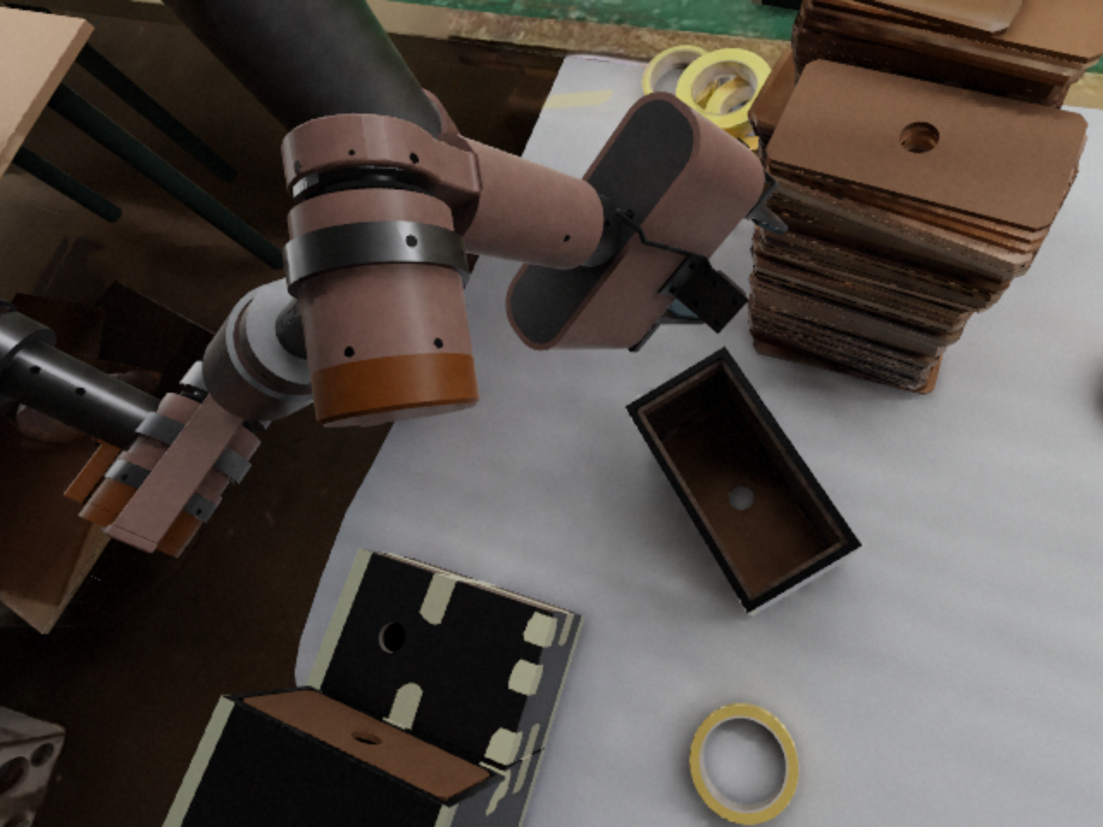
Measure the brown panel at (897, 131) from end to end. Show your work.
True size ≈ 19.3 cm
Edges: (787, 102), (1068, 176)
Size in the image = sqrt((1068 - 787)^2 + (176 - 102)^2) = 291 px
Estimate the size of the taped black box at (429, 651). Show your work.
True size ≈ 23.2 cm
Edges: (331, 618), (560, 696)
Size in the image = sqrt((560 - 331)^2 + (696 - 618)^2) = 242 px
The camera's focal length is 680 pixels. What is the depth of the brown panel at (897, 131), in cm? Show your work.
Depth = focal length * true size / size in the image = 680 * 19.3 / 291 = 45.1 cm
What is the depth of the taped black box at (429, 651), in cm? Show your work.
Depth = focal length * true size / size in the image = 680 * 23.2 / 242 = 65.2 cm
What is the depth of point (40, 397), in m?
0.425
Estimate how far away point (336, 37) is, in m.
0.660
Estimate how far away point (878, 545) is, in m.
0.671
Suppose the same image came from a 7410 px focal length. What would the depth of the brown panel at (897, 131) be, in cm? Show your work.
Depth = focal length * true size / size in the image = 7410 * 19.3 / 291 = 491.5 cm
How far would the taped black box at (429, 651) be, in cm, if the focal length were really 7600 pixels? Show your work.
Depth = focal length * true size / size in the image = 7600 * 23.2 / 242 = 728.6 cm
